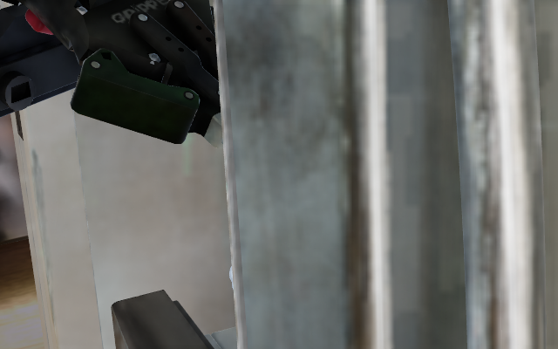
Is point (354, 285) less than 40 in from the camera? (yes/no)
=> yes
how far is it point (193, 124) to point (350, 208)
Answer in inches. Answer in a sentence.
=> The distance is about 7.0 in.
how far apart point (368, 196) and point (434, 198)
Answer in inches. Tell me briefly.
=> Approximately 1.2 in.
Need depth of point (368, 196) from the camera. Answer in inches. Answer in a sentence.
=> It's about 18.2 in away.
Can you tell me whether point (350, 208) or point (193, 124) is closer to the camera? Answer in a sentence.
=> Point (350, 208) is the nearer one.
